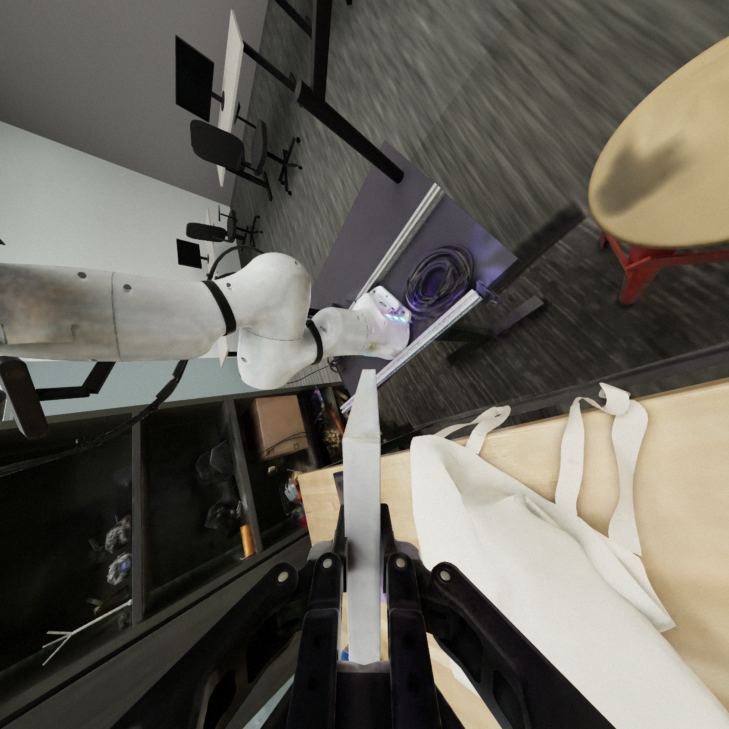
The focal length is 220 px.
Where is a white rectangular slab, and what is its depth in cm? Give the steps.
Location: (359, 597)
Opposite edges: (344, 517), (380, 517)
Span in pixels = 380 - 344 = 36 px
Real span: about 1.9 cm
Distance from the camera = focal length * real span / span in pixels = 220 * 1.9 / 36 = 11.6 cm
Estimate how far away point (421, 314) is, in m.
0.576
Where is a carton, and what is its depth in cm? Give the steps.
Location: (263, 413)
Opposite edges: (266, 397), (279, 456)
Span in pixels = sqrt((279 - 266)^2 + (456 - 397)^2) = 60 px
Real span: about 34.6 cm
Distance from the camera = focal length * real span / span in pixels = 220 * 34.6 / 60 = 126.9 cm
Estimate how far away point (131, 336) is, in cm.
25.2
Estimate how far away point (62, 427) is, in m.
0.856
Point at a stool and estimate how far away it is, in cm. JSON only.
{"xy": [642, 199], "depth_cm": 44.3}
